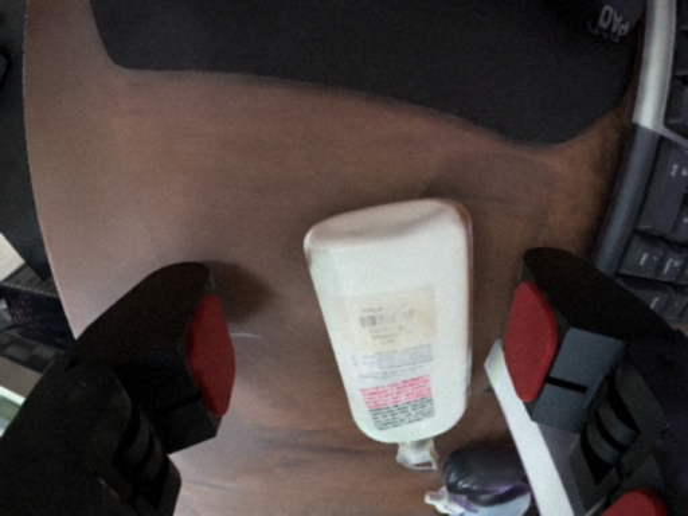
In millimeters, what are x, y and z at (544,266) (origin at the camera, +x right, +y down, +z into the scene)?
(64, 3, 100)

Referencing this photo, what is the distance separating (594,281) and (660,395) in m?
0.049

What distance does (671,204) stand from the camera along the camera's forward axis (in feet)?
0.295

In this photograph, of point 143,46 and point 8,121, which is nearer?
point 143,46

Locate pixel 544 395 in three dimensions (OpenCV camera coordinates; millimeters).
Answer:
(58, 40, 84)

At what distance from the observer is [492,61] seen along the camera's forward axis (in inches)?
3.51

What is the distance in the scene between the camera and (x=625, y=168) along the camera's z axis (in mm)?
95

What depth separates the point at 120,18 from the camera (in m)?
0.079

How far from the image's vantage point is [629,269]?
0.342ft

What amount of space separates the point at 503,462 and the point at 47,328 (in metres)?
1.075

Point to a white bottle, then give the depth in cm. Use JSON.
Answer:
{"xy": [394, 289], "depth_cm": 9.8}

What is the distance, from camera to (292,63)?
0.298 ft

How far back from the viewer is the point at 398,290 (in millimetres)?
98

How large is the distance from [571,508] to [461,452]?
116mm

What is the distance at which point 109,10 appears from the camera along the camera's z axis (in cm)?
7.7

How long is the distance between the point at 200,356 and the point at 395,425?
0.084 m

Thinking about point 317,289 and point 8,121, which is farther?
point 8,121
